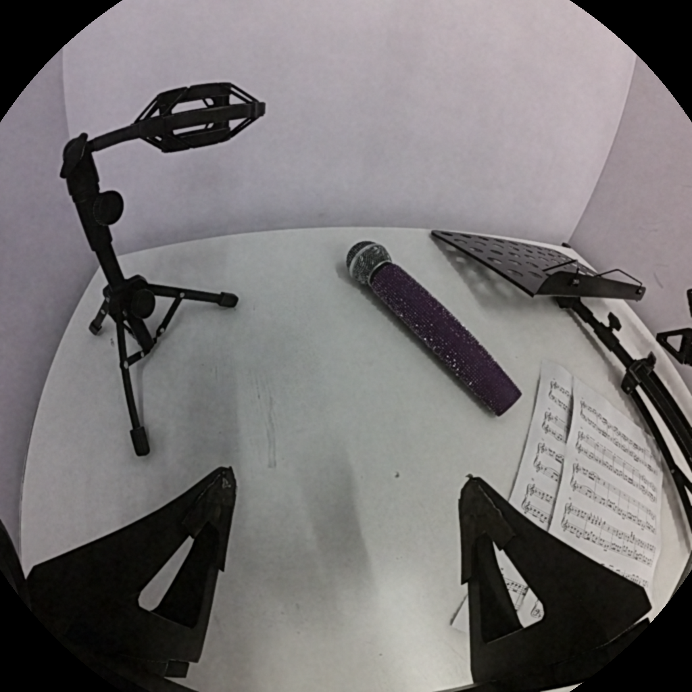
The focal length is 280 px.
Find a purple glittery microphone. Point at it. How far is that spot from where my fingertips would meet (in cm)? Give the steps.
Where the fingertips would meet: at (348, 491), depth: about 9.3 cm
Purple glittery microphone: at (430, 329), depth: about 25.1 cm
Forward = object depth - fingertip depth = 25.1 - 9.3 = 15.8 cm
Right of the fingertips: about 7.6 cm
Down from the fingertips: about -6.8 cm
Straight-line distance = sqrt(forward^2 + right^2 + down^2) = sqrt(15.8^2 + 7.6^2 + (-6.8)^2) = 18.8 cm
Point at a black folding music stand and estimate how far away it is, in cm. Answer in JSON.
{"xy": [576, 288], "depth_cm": 26.0}
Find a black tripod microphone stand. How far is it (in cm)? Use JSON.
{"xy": [119, 302], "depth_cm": 15.8}
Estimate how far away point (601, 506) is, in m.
0.16
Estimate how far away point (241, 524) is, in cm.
15.2
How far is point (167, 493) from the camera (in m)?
0.15
